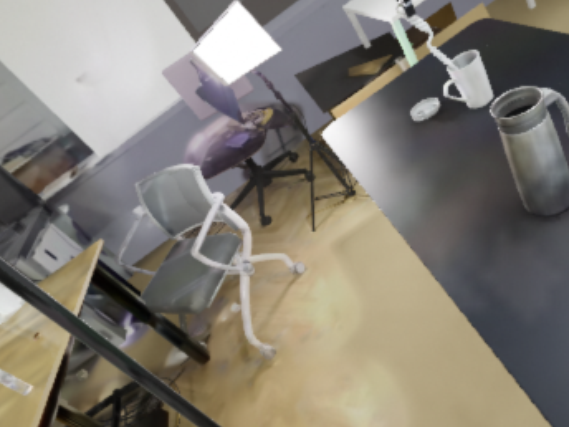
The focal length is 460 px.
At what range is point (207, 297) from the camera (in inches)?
75.31

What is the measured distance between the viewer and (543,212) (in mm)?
787

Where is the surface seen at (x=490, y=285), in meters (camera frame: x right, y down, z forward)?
(0.384, 0.127, 0.770)

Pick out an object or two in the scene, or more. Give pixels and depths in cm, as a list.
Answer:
- white mug [473, 95]: 113.3 cm
- silver cup [523, 141]: 70.6 cm

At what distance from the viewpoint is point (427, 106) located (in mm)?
1290

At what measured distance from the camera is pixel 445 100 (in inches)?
50.26

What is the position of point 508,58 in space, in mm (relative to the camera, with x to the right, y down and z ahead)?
(669, -442, 1232)

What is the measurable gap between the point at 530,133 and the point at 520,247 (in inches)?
8.46

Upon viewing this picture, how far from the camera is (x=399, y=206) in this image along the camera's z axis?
107.2 cm

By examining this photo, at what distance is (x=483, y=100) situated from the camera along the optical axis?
1.14 m

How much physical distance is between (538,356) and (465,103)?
2.557 ft

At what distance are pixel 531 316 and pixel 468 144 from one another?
0.52 m

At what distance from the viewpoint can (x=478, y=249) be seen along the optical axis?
2.756ft

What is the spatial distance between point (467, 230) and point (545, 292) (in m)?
0.22

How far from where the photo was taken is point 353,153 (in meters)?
1.38

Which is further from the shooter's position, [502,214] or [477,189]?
[477,189]
